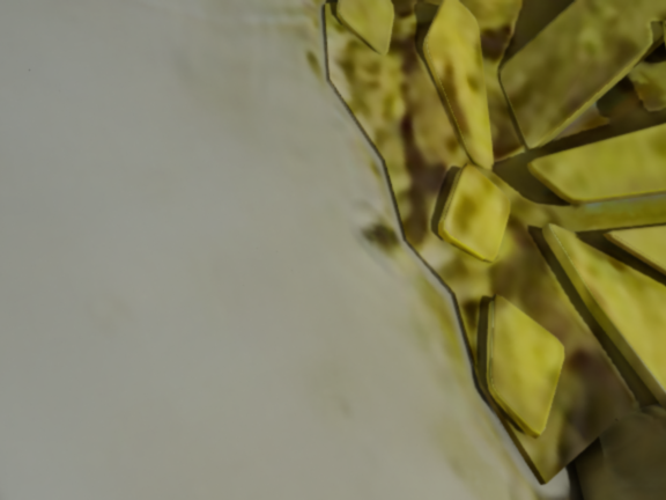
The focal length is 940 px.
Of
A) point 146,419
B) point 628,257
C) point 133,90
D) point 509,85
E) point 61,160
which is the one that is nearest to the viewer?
point 146,419

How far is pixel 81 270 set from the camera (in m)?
0.234

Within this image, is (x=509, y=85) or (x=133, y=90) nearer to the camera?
(x=133, y=90)

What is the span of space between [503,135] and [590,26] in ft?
0.153

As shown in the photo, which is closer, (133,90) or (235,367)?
(235,367)

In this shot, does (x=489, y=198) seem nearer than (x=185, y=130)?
No

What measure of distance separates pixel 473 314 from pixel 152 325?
0.336ft

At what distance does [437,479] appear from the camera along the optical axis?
0.256 m

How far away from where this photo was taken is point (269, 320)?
255 mm

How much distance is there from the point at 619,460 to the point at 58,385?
0.517ft

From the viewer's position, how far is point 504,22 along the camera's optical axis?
0.332 metres

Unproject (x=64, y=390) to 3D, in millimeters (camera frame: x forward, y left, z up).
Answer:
(217, 62, -32)

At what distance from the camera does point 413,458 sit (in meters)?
0.256

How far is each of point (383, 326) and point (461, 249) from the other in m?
0.041

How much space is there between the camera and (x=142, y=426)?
8.75 inches

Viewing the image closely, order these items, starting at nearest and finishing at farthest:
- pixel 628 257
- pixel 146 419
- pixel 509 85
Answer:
pixel 146 419 < pixel 628 257 < pixel 509 85

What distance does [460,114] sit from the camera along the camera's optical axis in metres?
0.312

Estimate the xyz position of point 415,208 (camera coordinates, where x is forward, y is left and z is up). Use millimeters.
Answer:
(299, -26, 13)

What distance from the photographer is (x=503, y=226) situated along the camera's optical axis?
298 millimetres

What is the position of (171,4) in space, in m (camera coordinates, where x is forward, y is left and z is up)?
(0.295, 0.051, 0.077)

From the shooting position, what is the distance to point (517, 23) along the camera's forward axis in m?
0.332

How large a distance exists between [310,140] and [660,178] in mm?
108

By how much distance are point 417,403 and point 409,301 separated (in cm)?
3.3
